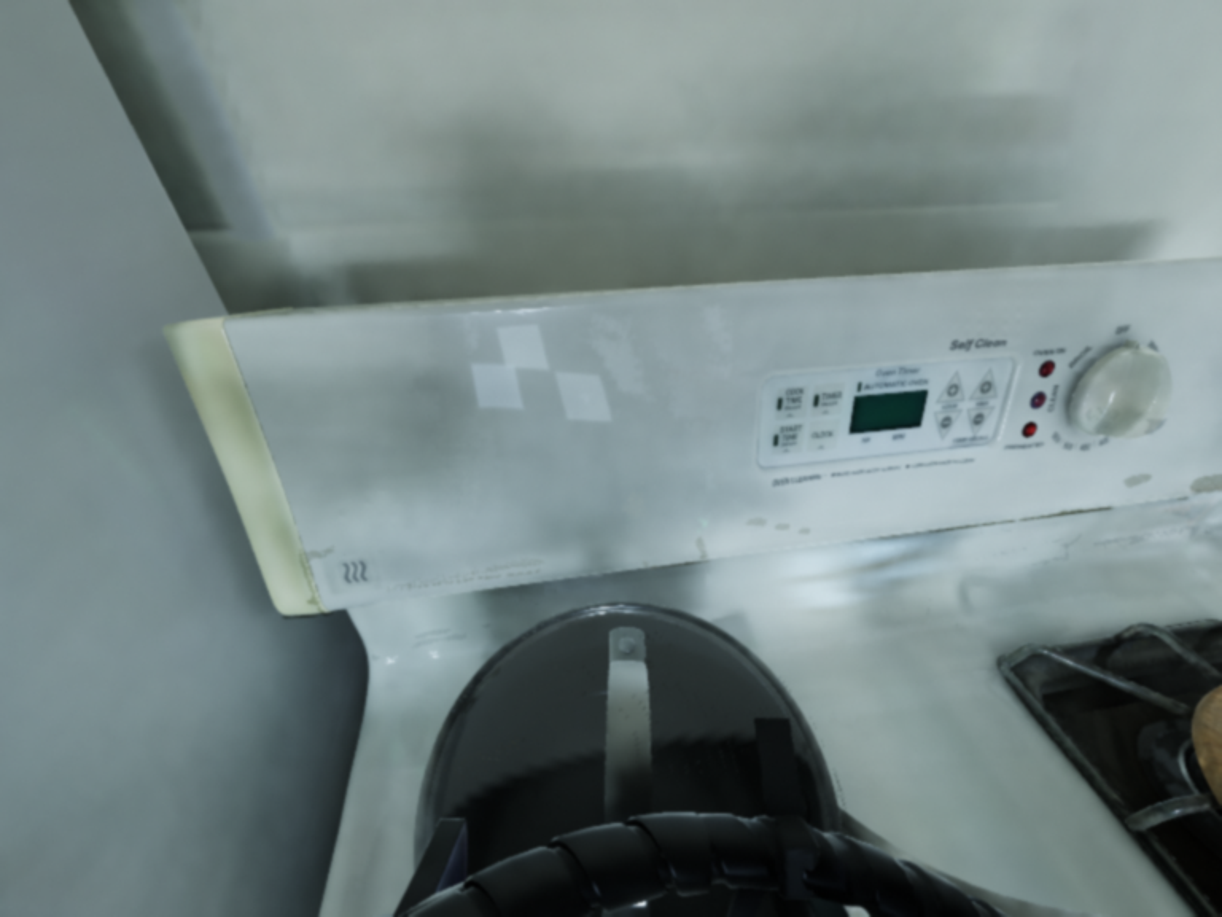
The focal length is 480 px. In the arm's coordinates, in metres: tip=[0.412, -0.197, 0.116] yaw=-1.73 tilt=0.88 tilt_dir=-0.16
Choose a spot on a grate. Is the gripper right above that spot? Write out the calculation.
Grate: at (1181, 881)
Going straight down, the gripper lands at: (617, 841)
Offset right in the picture ≈ 0.313 m
Offset up in the picture ≈ 0.016 m, after correcting for the viewing angle (in raw pixels, the point is below the landing spot)
Picture right, in the arm's axes = (cos(yaw), sin(yaw)) = (cos(-1.73), sin(-1.73)) = (-0.159, -0.987)
Picture up, in the arm's axes = (-sin(yaw), cos(yaw)) = (0.987, -0.159)
Move = offset right × picture right + offset up × picture up = 0.313 × (-0.159, -0.987) + 0.016 × (0.987, -0.159) = (-0.034, -0.311) m
New position = tip + move = (0.412, -0.197) + (-0.034, -0.311) = (0.378, -0.508) m
Distance to move = √((-0.034)² + (-0.311)²) = 0.313 m
Lined up (within 0.02 m)? 0.313 ≥ 0.02, so no
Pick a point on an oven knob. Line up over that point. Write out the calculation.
Oven knob: at (1130, 400)
Going straight down, the gripper lands at: (617, 841)
Offset right in the picture ≈ 0.279 m
Offset up in the picture ≈ 0.178 m
Picture right, in the arm's axes = (cos(yaw), sin(yaw)) = (cos(-1.73), sin(-1.73)) = (-0.159, -0.987)
Picture up, in the arm's axes = (-sin(yaw), cos(yaw)) = (0.987, -0.159)
Move = offset right × picture right + offset up × picture up = 0.279 × (-0.159, -0.987) + 0.178 × (0.987, -0.159) = (0.131, -0.304) m
New position = tip + move = (0.412, -0.197) + (0.131, -0.304) = (0.543, -0.501) m
Distance to move = √(0.131² + (-0.304)²) = 0.331 m
Already lined up (within 0.02 m)? 0.331 ≥ 0.02, so no
